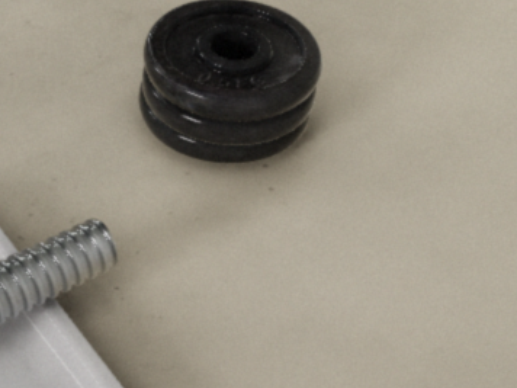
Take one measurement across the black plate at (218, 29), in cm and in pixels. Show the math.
Real span ≈ 9.2 cm
Edge pixels: (144, 60), (322, 60)
Span in the image = 322 - 144 = 178 px
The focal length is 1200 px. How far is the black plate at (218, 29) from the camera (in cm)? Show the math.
Distance from the camera = focal length · real span / span in the image = 1200 · 9.2 / 178 = 62.0 cm
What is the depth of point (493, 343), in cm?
54.7
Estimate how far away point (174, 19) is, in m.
0.644
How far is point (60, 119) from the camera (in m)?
0.637
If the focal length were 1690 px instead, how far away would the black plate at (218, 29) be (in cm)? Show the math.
Distance from the camera = focal length · real span / span in the image = 1690 · 9.2 / 178 = 87.3 cm
